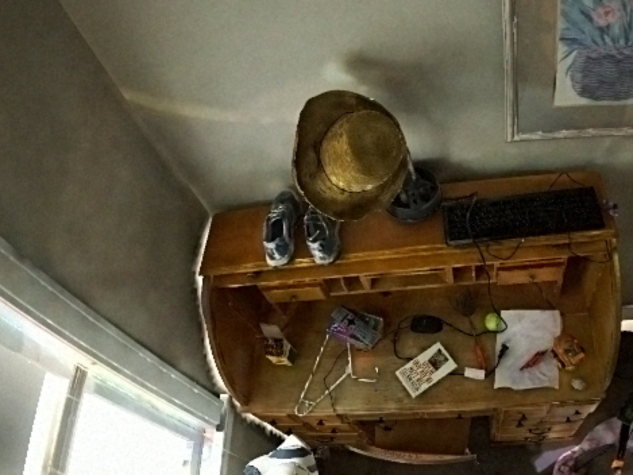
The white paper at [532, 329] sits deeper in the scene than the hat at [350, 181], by 455 mm.
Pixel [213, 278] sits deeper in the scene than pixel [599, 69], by 509 mm.
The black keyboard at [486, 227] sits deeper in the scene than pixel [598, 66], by 240 mm.
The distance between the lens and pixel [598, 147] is 1267 mm.
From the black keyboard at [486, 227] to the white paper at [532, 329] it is 472 mm.
